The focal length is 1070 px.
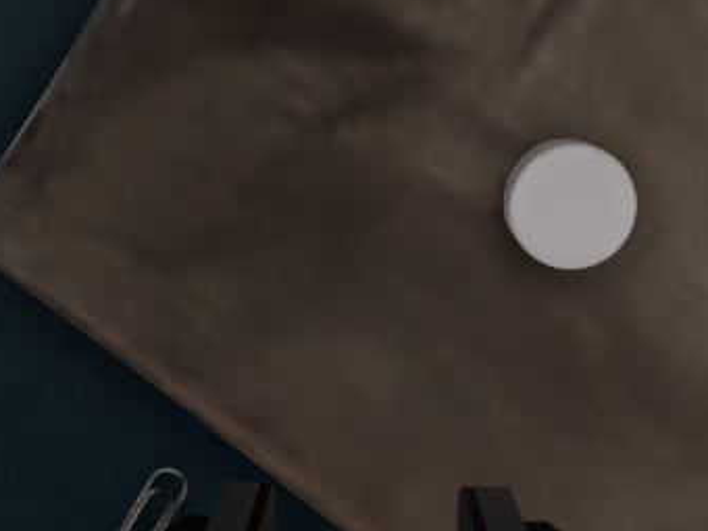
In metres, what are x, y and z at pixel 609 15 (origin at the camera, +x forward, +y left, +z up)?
(0.182, -0.043, 0.042)

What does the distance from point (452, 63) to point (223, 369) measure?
69mm

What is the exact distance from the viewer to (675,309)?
0.617 ft

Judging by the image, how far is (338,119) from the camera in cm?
18.5

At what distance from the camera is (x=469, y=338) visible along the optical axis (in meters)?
0.195

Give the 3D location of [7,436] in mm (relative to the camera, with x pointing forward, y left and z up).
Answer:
(226, 73, -36)

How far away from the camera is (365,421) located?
0.198 m

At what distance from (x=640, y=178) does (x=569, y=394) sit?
0.042 meters

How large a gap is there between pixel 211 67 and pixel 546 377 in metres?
0.082

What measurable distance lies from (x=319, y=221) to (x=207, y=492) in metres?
0.072

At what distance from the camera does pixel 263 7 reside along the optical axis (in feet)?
0.588

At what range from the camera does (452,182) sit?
0.185m

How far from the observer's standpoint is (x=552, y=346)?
0.193 metres

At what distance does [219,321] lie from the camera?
0.195 meters

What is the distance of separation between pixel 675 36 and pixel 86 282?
112 mm

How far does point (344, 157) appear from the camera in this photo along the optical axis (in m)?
0.186

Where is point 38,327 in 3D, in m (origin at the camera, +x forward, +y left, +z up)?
(0.221, 0.065, -0.013)

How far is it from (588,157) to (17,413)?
0.424 ft
